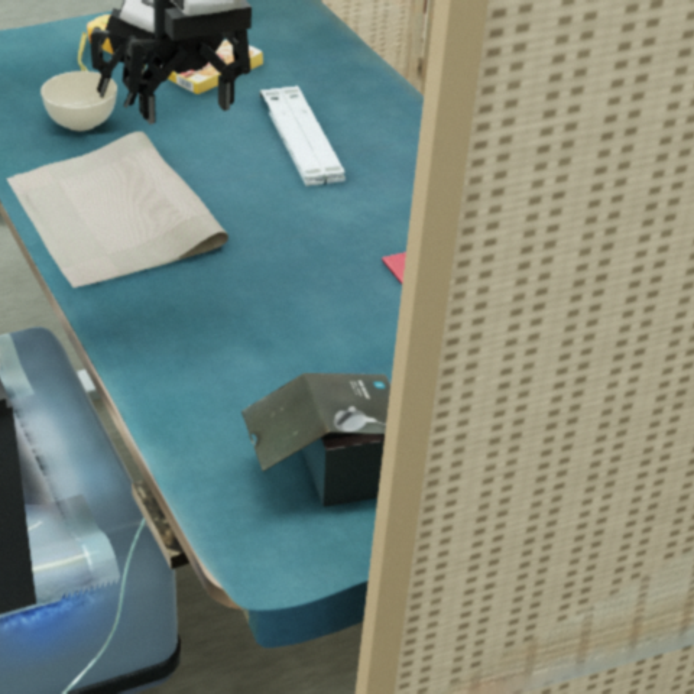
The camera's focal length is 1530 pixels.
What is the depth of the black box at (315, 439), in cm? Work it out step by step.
True size ~ 12.9 cm
Edge pixels: (315, 373), (315, 487)
Size in the image = 487 - 373 = 114 px
Depth = focal length * true size / size in the image = 1530 * 12.9 / 114 = 173.1 cm
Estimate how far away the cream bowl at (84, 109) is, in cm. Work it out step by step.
True size ~ 10.9 cm
Edge pixels: (43, 100), (115, 100)
Size in the image = 115 - 43 = 72 px
Depth = focal length * true size / size in the image = 1530 * 10.9 / 72 = 231.6 cm
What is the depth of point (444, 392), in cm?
137.7
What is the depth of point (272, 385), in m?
1.870
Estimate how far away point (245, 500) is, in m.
1.709
